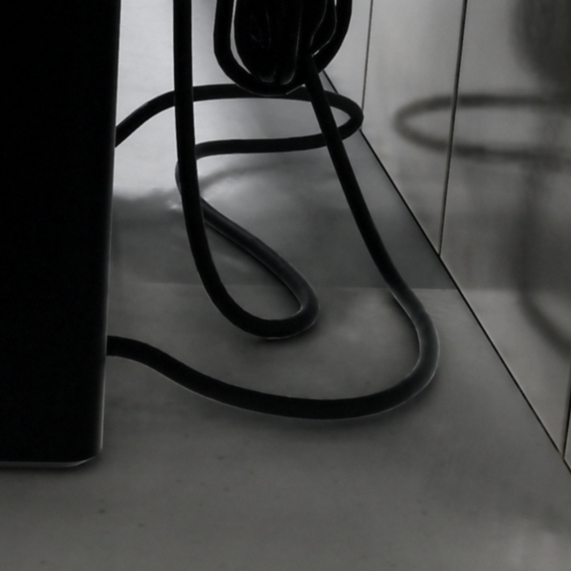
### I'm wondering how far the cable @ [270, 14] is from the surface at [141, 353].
approx. 20.6 centimeters

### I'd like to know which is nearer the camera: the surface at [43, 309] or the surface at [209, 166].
the surface at [43, 309]

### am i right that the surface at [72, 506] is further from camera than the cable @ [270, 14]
nope

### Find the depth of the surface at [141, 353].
approx. 64.4 centimeters

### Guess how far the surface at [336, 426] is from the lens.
approx. 64.6 centimeters

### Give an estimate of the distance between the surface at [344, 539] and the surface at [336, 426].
approx. 8.3 centimeters

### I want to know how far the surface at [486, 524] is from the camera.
approx. 58.5 centimeters

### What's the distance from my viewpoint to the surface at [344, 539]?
approx. 56.8 centimeters

